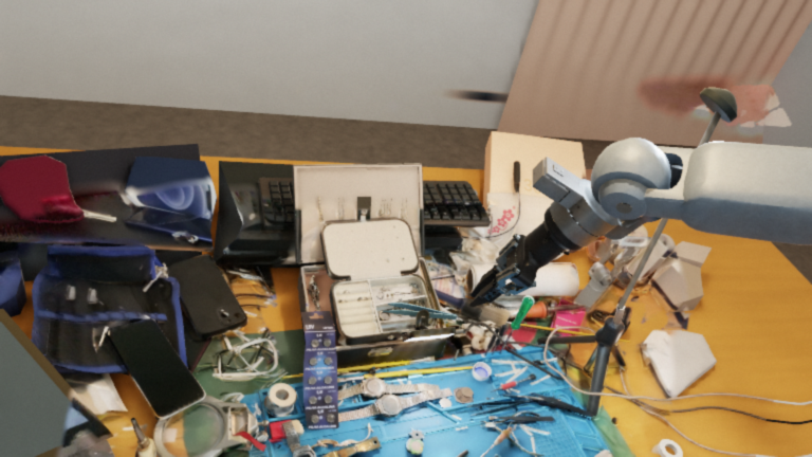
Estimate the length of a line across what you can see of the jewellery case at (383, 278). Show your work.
Physical size ~ 14.1 cm
Opposite edges: (331, 286), (413, 274)
Size in pixels = sqrt((413 - 331)**2 + (286 - 274)**2) = 83 px
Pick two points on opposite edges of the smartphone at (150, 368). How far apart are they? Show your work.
Physical size ~ 7.3 cm
Opposite edges: (132, 380), (176, 352)
Size in pixels = sqrt((176 - 132)**2 + (380 - 352)**2) = 52 px
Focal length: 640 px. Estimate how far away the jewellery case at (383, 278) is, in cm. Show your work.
Depth = focal length * physical size / size in pixels = 640 * 14.1 / 83 = 108.7 cm
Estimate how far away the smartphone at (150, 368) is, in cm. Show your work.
Depth = focal length * physical size / size in pixels = 640 * 7.3 / 52 = 89.8 cm
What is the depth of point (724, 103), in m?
0.822
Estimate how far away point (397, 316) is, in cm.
103.0
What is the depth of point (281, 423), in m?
0.909
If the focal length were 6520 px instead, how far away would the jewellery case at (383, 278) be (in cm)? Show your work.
Depth = focal length * physical size / size in pixels = 6520 * 14.1 / 83 = 1107.6 cm
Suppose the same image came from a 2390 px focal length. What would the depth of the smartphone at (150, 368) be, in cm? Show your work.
Depth = focal length * physical size / size in pixels = 2390 * 7.3 / 52 = 335.5 cm
